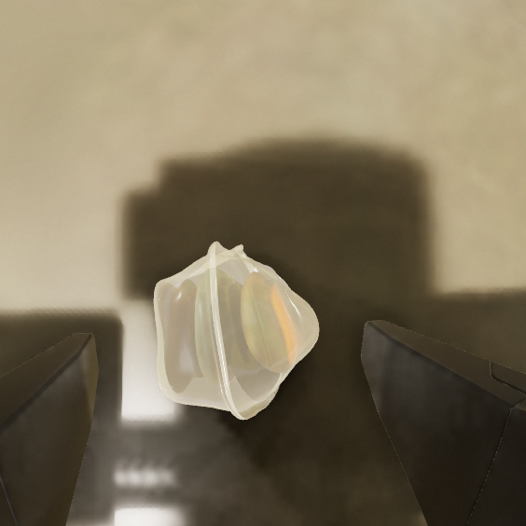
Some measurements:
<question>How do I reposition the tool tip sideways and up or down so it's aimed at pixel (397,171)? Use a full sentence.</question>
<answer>The gripper is lined up with pixel (397,171) once it moves 55 mm right and 35 mm up.</answer>
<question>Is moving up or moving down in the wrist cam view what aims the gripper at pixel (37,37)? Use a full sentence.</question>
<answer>To line up on pixel (37,37), the camera view shows the gripper should go up.</answer>
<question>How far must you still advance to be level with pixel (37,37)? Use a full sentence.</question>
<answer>In the gripper's forward direction, the gap from the tips to pixel (37,37) measures 72 mm.</answer>
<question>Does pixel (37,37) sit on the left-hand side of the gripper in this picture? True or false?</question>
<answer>true</answer>
